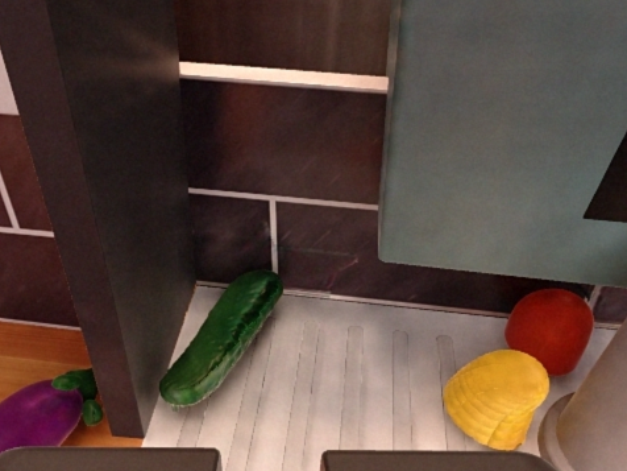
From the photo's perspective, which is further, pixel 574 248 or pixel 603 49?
pixel 574 248

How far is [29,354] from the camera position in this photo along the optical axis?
231 millimetres

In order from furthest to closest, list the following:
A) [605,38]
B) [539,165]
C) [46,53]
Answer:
[539,165] > [605,38] > [46,53]

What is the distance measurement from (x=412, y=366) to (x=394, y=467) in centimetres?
19.5

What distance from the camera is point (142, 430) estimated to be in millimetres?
203

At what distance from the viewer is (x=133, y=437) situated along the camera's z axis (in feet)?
0.673

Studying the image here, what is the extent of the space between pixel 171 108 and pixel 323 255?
86 millimetres

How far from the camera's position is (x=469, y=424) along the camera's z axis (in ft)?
0.693

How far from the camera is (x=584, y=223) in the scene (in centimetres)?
18.7

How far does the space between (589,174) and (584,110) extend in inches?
0.87

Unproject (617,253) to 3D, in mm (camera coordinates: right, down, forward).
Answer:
(93, 6, 195)

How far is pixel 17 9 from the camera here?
0.113 meters

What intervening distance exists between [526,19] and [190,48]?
0.244m

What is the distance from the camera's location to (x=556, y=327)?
222mm

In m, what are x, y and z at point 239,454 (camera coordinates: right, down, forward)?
(-0.025, 0.074, 0.204)

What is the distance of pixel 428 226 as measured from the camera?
0.193 m

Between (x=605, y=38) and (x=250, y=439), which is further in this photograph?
(x=250, y=439)
